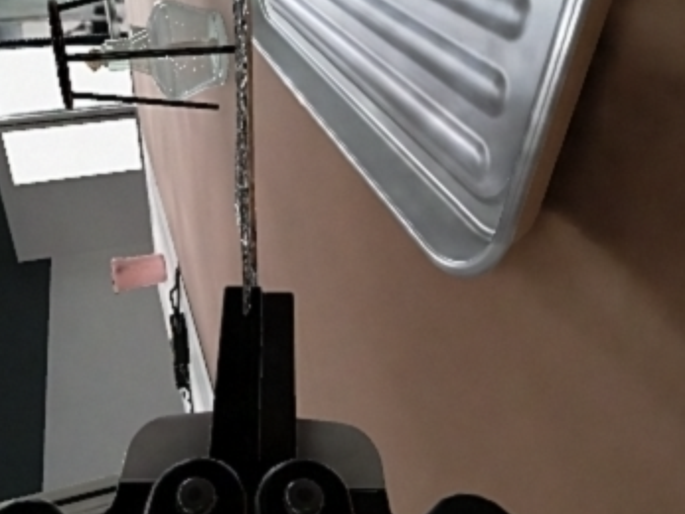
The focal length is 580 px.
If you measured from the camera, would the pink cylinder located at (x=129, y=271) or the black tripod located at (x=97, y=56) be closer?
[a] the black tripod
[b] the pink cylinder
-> [a] the black tripod
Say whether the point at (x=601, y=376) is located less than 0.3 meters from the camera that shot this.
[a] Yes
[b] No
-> [a] Yes
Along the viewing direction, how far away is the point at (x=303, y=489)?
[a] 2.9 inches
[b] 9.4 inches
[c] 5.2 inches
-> [a] 2.9 inches
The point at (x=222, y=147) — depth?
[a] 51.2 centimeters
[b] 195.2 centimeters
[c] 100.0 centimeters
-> [a] 51.2 centimeters
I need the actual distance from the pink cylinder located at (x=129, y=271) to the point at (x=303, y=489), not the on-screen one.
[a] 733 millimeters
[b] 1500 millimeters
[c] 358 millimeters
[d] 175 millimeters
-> [b] 1500 millimeters
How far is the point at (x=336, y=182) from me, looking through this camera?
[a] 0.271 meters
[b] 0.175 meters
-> [a] 0.271 meters
